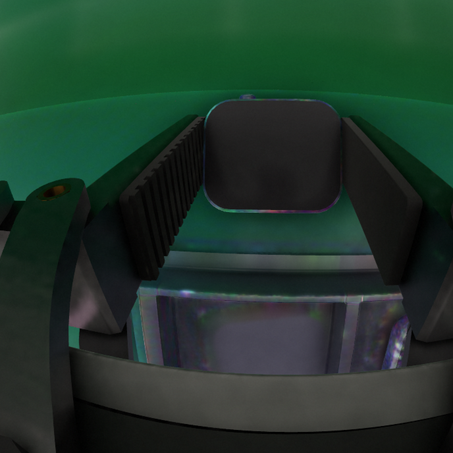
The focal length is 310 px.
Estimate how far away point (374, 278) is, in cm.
11.6
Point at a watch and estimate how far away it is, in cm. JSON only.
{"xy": [277, 170], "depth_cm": 10.2}
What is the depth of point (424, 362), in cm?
4.3
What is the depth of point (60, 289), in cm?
2.5
